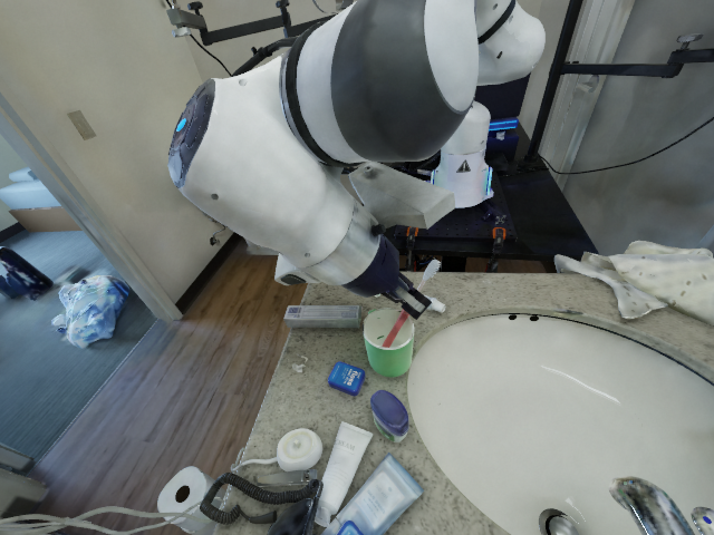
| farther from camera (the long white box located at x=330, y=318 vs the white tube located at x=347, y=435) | long white box |
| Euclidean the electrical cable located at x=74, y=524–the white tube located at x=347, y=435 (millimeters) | 309 |
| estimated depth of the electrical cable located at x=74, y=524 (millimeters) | 273 |
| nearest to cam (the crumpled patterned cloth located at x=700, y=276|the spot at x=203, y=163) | spot at x=203, y=163 |
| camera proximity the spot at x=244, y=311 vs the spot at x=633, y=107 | spot at x=633, y=107 |
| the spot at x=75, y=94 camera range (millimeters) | 1164 |
